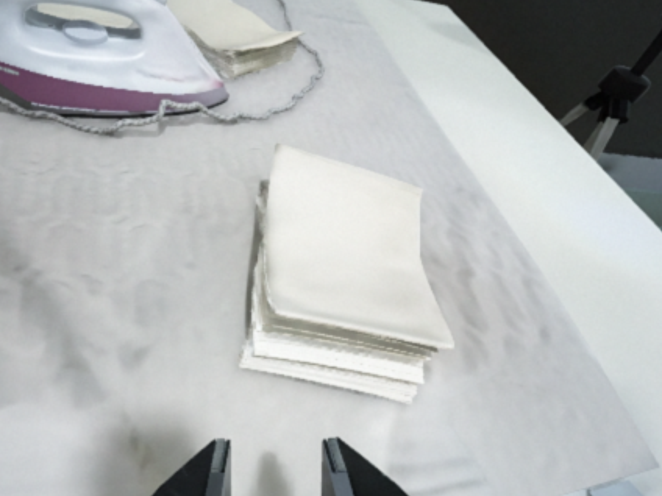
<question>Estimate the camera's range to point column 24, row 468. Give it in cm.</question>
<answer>Looks like 19.9 cm.</answer>
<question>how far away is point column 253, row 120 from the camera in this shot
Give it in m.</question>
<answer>0.475 m.</answer>
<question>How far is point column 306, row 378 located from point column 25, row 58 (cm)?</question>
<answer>I get 35.8 cm.</answer>
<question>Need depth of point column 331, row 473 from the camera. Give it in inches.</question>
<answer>5.6 in or so.</answer>
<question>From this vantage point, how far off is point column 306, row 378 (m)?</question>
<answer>The camera is 0.280 m from point column 306, row 378.</answer>
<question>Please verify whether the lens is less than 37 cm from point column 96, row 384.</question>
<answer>yep</answer>
